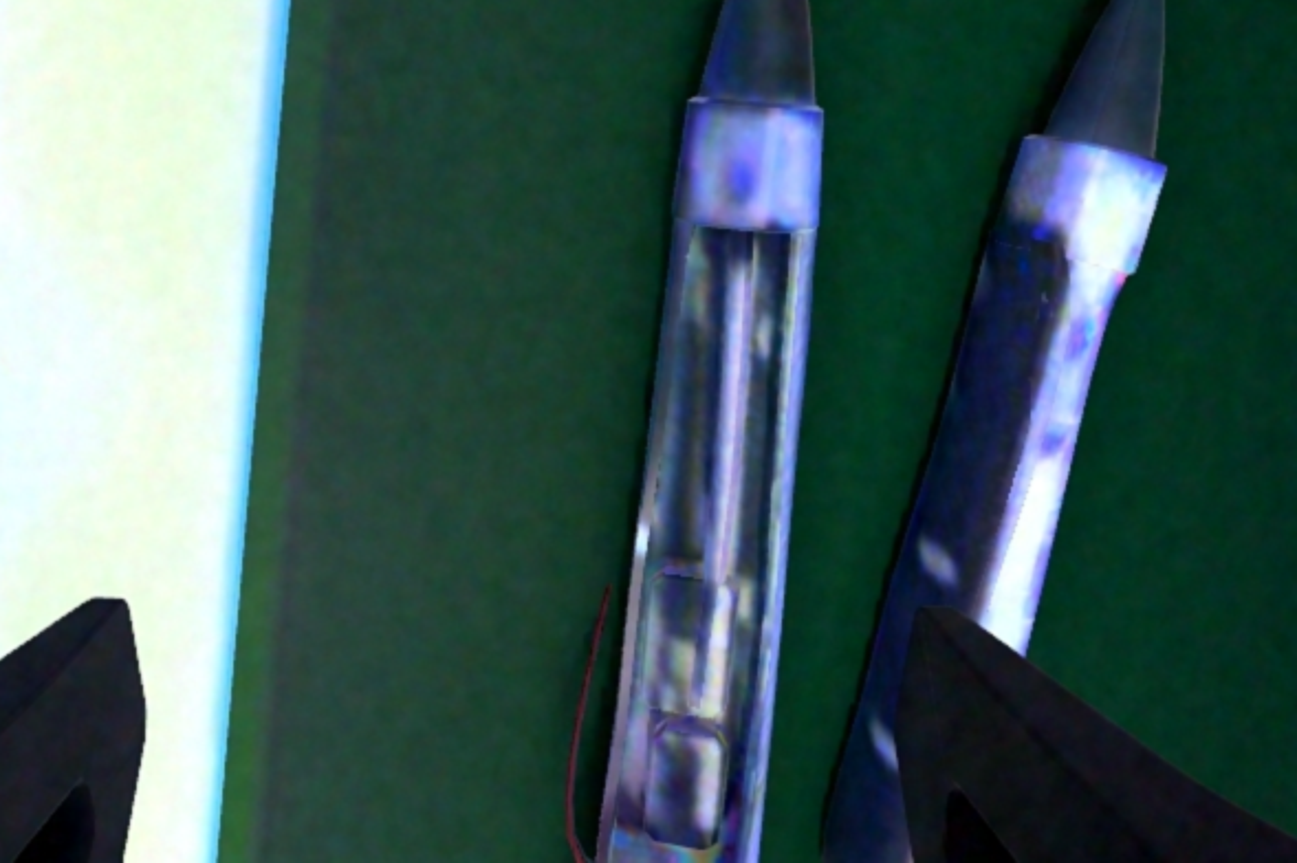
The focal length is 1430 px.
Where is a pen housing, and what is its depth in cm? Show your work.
Pixel: (729, 373)
Opposite edges: (654, 383), (801, 398)
Size in pixels = sqrt((801 - 654)**2 + (398 - 383)**2) = 148 px
True size ~ 2.3 cm
Depth = focal length * true size / size in pixels = 1430 * 2.3 / 148 = 22.2 cm
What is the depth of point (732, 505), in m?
0.226
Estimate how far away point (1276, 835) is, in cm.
7.7
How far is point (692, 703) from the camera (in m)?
0.233
